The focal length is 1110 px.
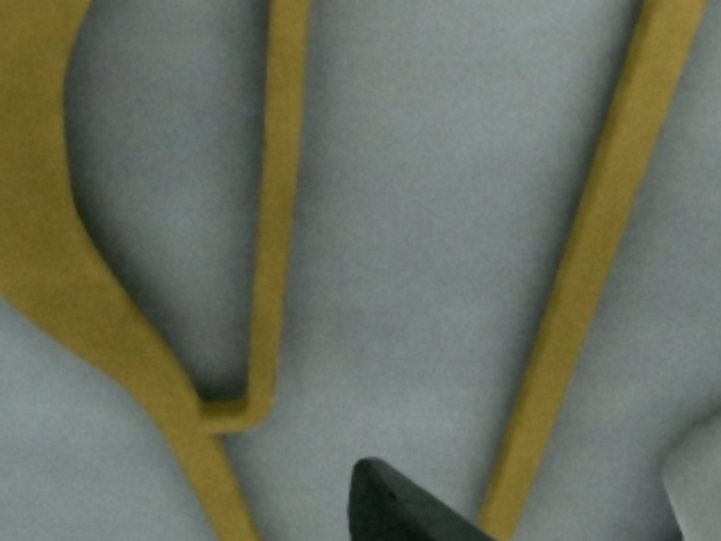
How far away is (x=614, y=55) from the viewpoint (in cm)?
19.6

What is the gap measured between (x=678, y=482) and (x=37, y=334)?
0.490ft

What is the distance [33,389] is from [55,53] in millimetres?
112

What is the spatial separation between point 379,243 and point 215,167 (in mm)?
38

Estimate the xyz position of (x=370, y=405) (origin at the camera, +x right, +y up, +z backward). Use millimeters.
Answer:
(2, -31, -267)

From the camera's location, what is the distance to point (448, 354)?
25.3 centimetres

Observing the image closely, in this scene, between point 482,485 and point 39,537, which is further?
point 39,537

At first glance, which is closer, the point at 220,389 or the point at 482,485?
the point at 220,389

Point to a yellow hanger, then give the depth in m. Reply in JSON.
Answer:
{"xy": [14, 128], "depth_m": 0.190}

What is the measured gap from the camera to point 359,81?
0.20 m

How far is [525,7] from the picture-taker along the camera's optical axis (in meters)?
0.19

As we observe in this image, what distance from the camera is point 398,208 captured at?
22.2 centimetres

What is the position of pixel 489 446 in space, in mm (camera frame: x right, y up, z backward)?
(30, -41, -277)

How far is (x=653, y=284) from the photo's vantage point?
236 mm

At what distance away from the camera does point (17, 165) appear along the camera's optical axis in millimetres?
196

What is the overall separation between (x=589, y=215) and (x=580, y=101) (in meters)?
0.02

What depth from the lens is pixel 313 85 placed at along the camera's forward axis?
20.0 centimetres
